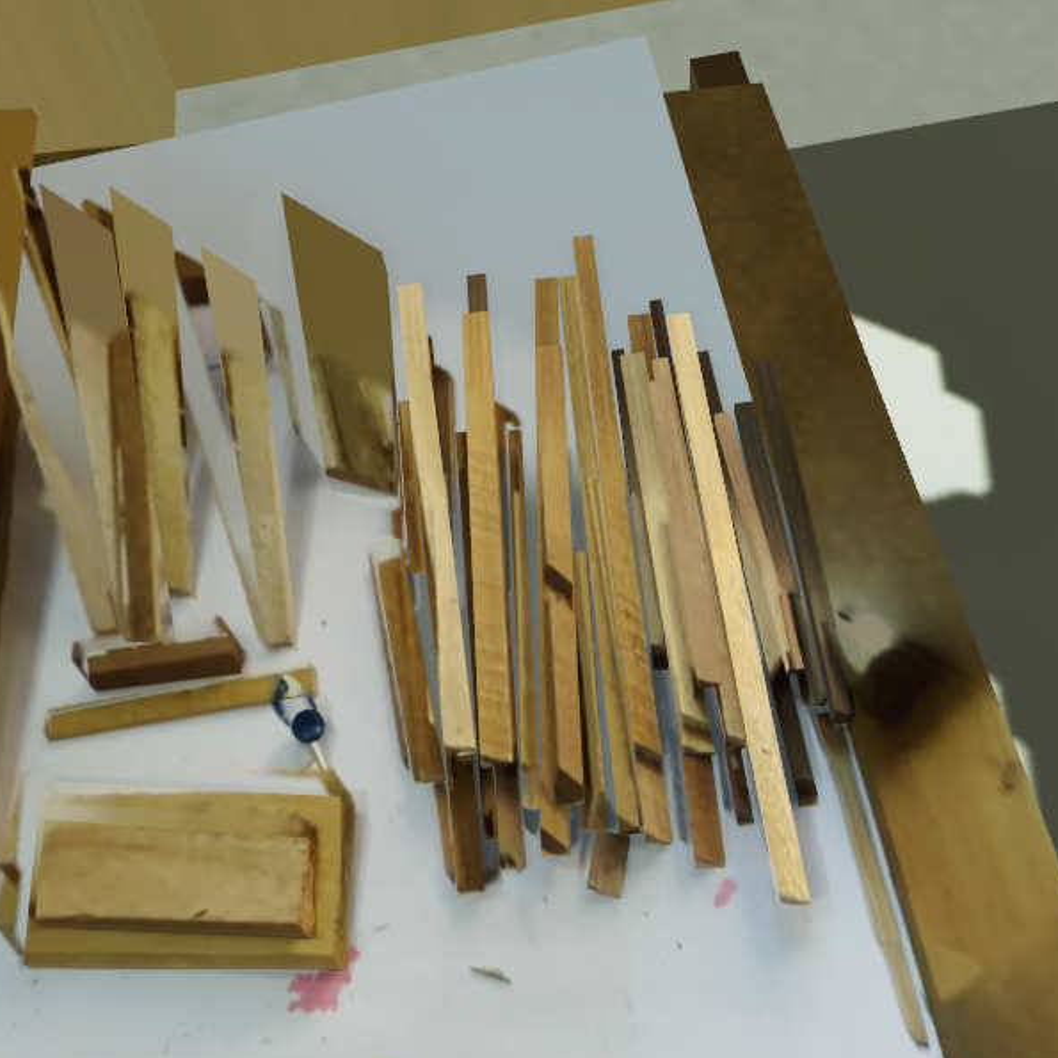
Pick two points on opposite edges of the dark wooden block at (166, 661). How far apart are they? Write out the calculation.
Actual size ≈ 11.6 cm
Endpoints: (89, 672), (236, 653)
Size in pixels = √((236 − 89)² + (672 − 653)²) = 148 px
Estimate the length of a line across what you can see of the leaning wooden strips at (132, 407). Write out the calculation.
Actual size ≈ 8.1 cm
Endpoints: (82, 416), (183, 398)
Size in pixels = √((183 − 82)² + (416 − 398)²) = 103 px
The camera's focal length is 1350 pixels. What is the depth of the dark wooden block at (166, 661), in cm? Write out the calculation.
Depth = focal length × actual size / size in pixels = 1350 × 11.6 / 148 = 105.8 cm
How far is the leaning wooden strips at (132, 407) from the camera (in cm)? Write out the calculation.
Depth = focal length × actual size / size in pixels = 1350 × 8.1 / 103 = 106.2 cm
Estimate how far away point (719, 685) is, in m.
0.94
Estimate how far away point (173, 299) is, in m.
1.11
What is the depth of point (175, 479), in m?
1.09
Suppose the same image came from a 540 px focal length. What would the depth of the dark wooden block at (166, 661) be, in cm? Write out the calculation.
Depth = focal length × actual size / size in pixels = 540 × 11.6 / 148 = 42.3 cm
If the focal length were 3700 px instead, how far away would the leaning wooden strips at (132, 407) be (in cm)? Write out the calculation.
Depth = focal length × actual size / size in pixels = 3700 × 8.1 / 103 = 291.0 cm
